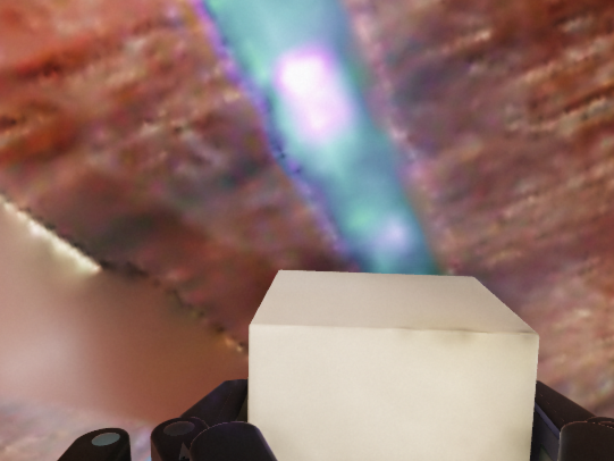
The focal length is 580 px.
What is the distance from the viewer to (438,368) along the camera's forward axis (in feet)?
0.39

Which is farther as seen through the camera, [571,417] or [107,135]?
[107,135]

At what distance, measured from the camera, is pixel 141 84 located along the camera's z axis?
18.6cm

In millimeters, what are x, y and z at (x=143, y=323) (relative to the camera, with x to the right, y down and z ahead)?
(-54, 31, 195)

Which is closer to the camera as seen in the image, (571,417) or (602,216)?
(571,417)

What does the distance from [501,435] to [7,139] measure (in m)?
0.17

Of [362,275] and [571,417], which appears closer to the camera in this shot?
[571,417]

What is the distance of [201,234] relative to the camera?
7.50 inches

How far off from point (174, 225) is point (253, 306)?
0.04 m

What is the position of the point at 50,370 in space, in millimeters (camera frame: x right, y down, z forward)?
(-85, 47, 199)

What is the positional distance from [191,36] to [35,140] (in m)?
0.06

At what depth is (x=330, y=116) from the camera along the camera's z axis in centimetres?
18.4

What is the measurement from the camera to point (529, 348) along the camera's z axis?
0.386ft

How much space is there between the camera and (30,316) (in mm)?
197

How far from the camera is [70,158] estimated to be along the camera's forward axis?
0.19 m

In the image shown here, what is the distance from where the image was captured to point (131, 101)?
0.19m

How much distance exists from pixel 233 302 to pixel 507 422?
10.0cm

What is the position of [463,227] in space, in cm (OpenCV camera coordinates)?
(5.0, -0.1, 18.5)

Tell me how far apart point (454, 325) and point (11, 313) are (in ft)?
0.49

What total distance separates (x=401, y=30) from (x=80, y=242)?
4.82 inches

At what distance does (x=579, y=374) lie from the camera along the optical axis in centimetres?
18.8
